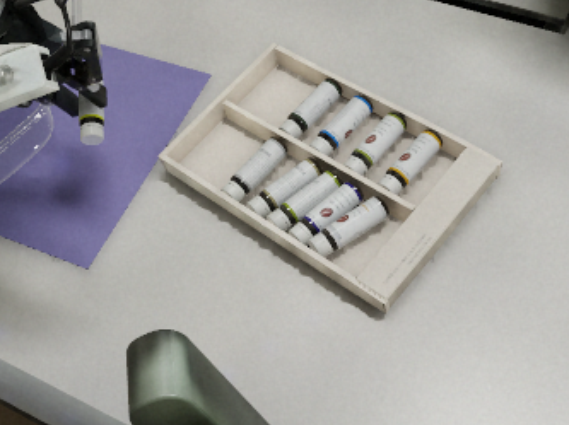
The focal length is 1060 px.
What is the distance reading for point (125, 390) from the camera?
942 mm

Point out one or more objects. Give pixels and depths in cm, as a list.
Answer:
- bottle (301, 200): 99.2 cm

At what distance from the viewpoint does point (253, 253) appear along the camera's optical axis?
3.280ft

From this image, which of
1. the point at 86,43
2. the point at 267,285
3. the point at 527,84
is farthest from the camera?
the point at 527,84

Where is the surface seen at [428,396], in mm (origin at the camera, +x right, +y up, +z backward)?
(119, -153, -891)

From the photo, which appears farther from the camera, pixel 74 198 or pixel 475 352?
pixel 74 198

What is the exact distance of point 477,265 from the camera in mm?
952

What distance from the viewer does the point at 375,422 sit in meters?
0.89

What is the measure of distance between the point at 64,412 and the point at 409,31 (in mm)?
527

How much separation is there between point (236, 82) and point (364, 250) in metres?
0.24

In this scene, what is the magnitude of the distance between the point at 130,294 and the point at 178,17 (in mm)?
360

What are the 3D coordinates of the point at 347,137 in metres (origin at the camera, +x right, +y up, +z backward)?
(0.062, 0.074, -1.045)

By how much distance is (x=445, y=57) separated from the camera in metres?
1.10

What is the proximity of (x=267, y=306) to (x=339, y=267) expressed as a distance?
7.5 centimetres

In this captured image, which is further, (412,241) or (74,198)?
(74,198)

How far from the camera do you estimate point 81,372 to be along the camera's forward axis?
0.96 metres

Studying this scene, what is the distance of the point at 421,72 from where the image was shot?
1.09 metres

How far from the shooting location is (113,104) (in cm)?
113.4
